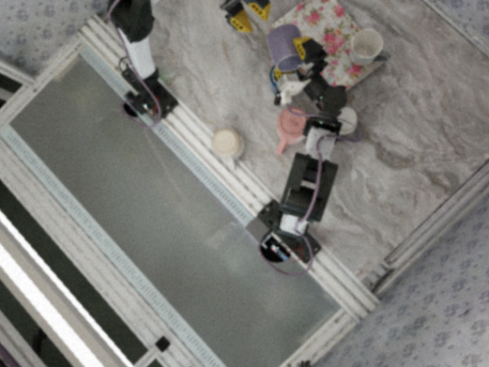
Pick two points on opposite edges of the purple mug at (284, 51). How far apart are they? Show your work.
Physical size ~ 11.3 cm
Edges: (283, 24), (286, 71)
Size in the image = sqrt((286 - 283)**2 + (71 - 24)**2) = 47 px
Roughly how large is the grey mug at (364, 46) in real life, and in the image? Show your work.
Physical size ~ 9.3 cm
Edges: (349, 49), (383, 44)
Size in the image = sqrt((383 - 349)**2 + (49 - 44)**2) = 34 px
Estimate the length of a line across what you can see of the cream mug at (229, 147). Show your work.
Physical size ~ 10.2 cm
Edges: (216, 131), (238, 157)
Size in the image = sqrt((238 - 216)**2 + (157 - 131)**2) = 34 px
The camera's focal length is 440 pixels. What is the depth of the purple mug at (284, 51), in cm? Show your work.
Depth = focal length * physical size / size in the image = 440 * 11.3 / 47 = 105.8 cm
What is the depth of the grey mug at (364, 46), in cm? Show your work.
Depth = focal length * physical size / size in the image = 440 * 9.3 / 34 = 120.4 cm
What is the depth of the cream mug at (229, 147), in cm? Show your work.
Depth = focal length * physical size / size in the image = 440 * 10.2 / 34 = 132.0 cm
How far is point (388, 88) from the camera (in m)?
1.277
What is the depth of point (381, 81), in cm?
128.1
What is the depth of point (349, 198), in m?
1.270
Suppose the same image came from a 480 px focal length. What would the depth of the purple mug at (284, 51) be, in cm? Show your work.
Depth = focal length * physical size / size in the image = 480 * 11.3 / 47 = 115.4 cm
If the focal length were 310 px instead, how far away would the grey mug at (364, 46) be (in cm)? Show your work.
Depth = focal length * physical size / size in the image = 310 * 9.3 / 34 = 84.8 cm
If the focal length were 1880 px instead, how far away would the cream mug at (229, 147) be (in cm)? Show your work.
Depth = focal length * physical size / size in the image = 1880 * 10.2 / 34 = 564.0 cm
